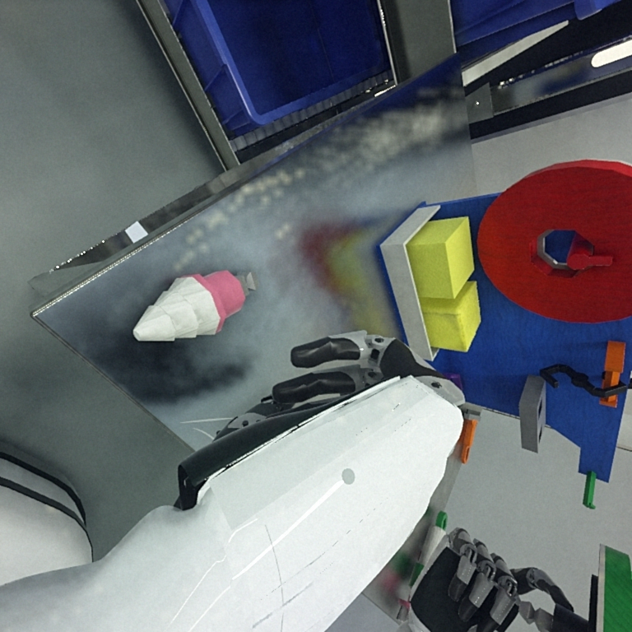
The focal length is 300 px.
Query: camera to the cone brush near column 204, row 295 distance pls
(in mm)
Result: around 144 millimetres
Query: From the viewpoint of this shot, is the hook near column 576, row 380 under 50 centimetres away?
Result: yes
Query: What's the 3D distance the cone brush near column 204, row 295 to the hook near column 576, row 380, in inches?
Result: around 14.5 inches
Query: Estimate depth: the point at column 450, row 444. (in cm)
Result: around 9.0 centimetres
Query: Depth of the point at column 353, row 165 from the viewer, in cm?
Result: around 26.0 centimetres
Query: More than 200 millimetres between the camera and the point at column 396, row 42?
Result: yes
